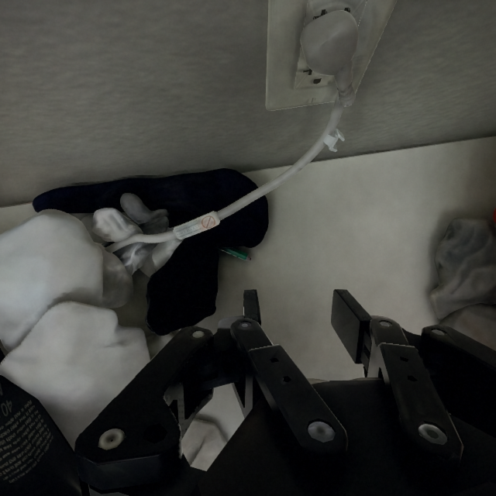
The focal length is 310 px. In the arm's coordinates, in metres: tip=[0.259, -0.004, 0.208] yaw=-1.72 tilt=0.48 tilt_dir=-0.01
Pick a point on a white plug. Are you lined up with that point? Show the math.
White plug: pixel (327, 46)
Spot straight below the gripper: (277, 307)
Offset right in the picture ≈ 0.019 m
Offset up in the picture ≈ 0.131 m
Picture right, in the arm's axes = (cos(yaw), sin(yaw)) = (cos(-1.72), sin(-1.72)) = (-0.149, -0.989)
Picture up, in the arm's axes = (-sin(yaw), cos(yaw)) = (0.989, -0.149)
Move = offset right · picture right + offset up · picture up = 0.019 · (-0.149, -0.989) + 0.131 · (0.989, -0.149) = (0.127, -0.038) m
Target = tip + move = (0.259, -0.004) + (0.127, -0.038) = (0.386, -0.042) m
Length of the move = √(0.127² + (-0.038)²) = 0.133 m
Lined up (within 0.02 m)? 0.133 ≥ 0.02, so no
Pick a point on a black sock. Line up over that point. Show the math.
Black sock: pixel (170, 311)
Spot straight below the gripper: (277, 307)
Offset right in the picture ≈ -0.093 m
Offset up in the picture ≈ -0.003 m
Picture right, in the arm's axes = (cos(yaw), sin(yaw)) = (cos(-1.72), sin(-1.72)) = (-0.149, -0.989)
Picture up, in the arm's axes = (-sin(yaw), cos(yaw)) = (0.989, -0.149)
Move = offset right · picture right + offset up · picture up = -0.093 · (-0.149, -0.989) + (-0.003) · (0.989, -0.149) = (0.011, 0.092) m
Target = tip + move = (0.259, -0.004) + (0.011, 0.092) = (0.270, 0.088) m
Length of the move = √(0.011² + 0.092²) = 0.093 m
Lined up already (within 0.02 m)? 0.093 ≥ 0.02, so no
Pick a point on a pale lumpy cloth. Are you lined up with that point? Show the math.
Pale lumpy cloth: pixel (110, 226)
Spot straight below the gripper: (277, 307)
Offset right in the picture ≈ -0.147 m
Offset up in the picture ≈ 0.070 m
Picture right, in the arm's axes = (cos(yaw), sin(yaw)) = (cos(-1.72), sin(-1.72)) = (-0.149, -0.989)
Picture up, in the arm's axes = (-sin(yaw), cos(yaw)) = (0.989, -0.149)
Move = offset right · picture right + offset up · picture up = -0.147 · (-0.149, -0.989) + 0.070 · (0.989, -0.149) = (0.091, 0.135) m
Target = tip + move = (0.259, -0.004) + (0.091, 0.135) = (0.350, 0.131) m
Length of the move = √(0.091² + 0.135²) = 0.163 m
Lined up (within 0.02 m)? 0.163 ≥ 0.02, so no
